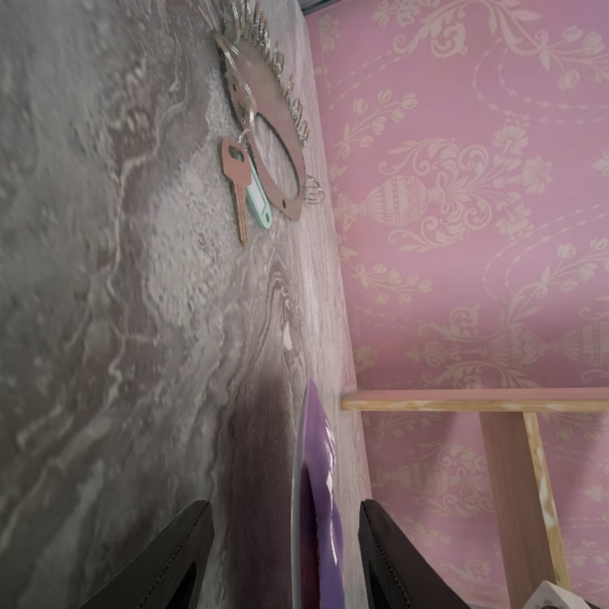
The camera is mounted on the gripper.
Tell me the distance from the viewpoint to the brown keyring at pixel [244, 65]. (in centimeters) Number only.
18.0
Tell me the distance from the viewpoint to the wooden shelf at pixel [515, 454]. (in centimeters) Number only.
35.0
Tell me the distance from the viewpoint to point [279, 475]. (in centimeters) Number only.
17.9
